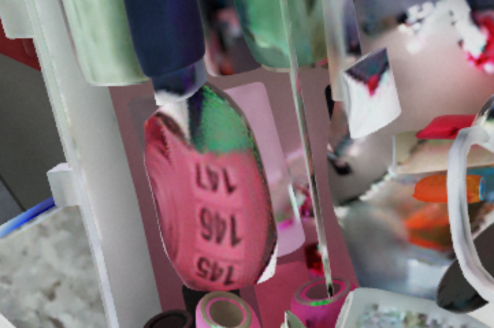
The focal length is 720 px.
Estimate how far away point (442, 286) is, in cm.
15.8
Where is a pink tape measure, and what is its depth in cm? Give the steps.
Position in the image: (237, 211)
Edges: (188, 98), (233, 289)
Apparent span = √((233 - 188)² + (289 - 98)²) = 196 px
True span ≈ 4.2 cm
Depth = focal length × true span / apparent span = 720 × 4.2 / 196 = 15.4 cm
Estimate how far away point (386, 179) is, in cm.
16.3
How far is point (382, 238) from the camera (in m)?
0.172
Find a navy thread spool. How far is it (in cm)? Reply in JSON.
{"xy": [162, 29], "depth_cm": 14.4}
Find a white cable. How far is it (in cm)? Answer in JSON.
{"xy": [481, 276], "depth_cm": 11.4}
